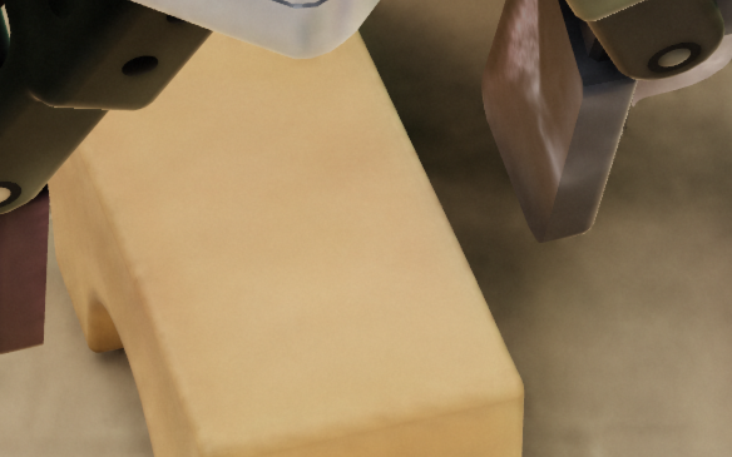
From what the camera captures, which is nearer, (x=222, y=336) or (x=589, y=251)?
(x=222, y=336)

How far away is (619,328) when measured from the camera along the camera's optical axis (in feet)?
1.692

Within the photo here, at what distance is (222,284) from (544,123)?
0.137ft

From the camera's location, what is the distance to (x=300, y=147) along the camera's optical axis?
1.579 feet

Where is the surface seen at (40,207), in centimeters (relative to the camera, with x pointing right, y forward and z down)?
(-3.4, 42.4, -0.2)

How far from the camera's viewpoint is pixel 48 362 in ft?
1.682

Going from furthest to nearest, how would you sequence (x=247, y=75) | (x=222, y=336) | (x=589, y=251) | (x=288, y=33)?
(x=589, y=251) → (x=247, y=75) → (x=222, y=336) → (x=288, y=33)

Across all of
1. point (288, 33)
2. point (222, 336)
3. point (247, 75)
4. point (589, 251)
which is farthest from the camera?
point (589, 251)

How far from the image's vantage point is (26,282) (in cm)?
43.8

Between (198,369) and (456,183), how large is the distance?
0.297 ft

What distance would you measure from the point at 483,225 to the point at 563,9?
94 millimetres

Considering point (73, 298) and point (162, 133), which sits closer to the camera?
point (162, 133)

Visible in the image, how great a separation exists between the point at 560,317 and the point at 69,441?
6.5 cm

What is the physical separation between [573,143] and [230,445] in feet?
0.164

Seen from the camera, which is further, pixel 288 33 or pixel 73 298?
pixel 73 298

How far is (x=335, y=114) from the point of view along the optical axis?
48.6cm

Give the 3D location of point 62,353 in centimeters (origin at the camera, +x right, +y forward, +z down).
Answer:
(-3.8, 51.4, 1.6)

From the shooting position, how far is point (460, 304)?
1.514ft

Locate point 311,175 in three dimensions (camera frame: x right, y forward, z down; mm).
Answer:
(-6, 477, -6)

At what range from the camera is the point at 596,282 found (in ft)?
1.713

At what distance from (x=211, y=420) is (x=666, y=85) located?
2.43 inches

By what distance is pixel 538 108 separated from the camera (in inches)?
17.87

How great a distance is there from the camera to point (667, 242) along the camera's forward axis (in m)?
0.527
